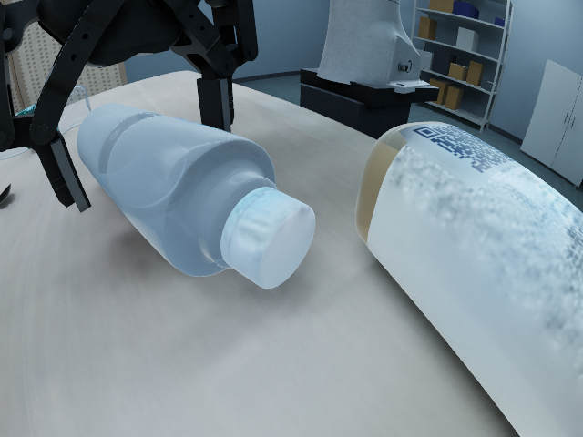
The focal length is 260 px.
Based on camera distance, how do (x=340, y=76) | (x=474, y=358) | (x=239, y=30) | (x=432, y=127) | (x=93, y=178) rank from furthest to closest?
(x=340, y=76) > (x=93, y=178) > (x=239, y=30) > (x=432, y=127) > (x=474, y=358)

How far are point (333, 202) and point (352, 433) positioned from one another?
0.120 m

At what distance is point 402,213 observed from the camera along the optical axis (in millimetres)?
82

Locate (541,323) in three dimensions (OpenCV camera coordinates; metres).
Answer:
(0.061, 0.026, 0.040)

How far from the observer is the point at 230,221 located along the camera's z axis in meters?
0.077

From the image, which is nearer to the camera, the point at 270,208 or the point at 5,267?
the point at 270,208

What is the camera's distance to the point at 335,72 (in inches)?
13.64

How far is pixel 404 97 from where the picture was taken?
14.00 inches

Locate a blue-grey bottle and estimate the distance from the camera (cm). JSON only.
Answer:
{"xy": [192, 160], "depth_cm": 7.5}

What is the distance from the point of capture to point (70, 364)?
2.70 inches

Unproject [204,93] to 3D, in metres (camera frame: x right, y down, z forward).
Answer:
(-0.052, -0.075, 0.139)

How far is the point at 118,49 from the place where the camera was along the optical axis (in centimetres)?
7.7

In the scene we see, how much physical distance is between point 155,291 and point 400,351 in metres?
0.104

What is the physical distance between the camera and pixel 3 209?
0.468 ft

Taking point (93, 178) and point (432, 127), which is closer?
point (432, 127)

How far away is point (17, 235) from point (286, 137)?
242mm

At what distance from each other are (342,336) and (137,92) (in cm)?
57.8

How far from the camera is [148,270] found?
11.0cm
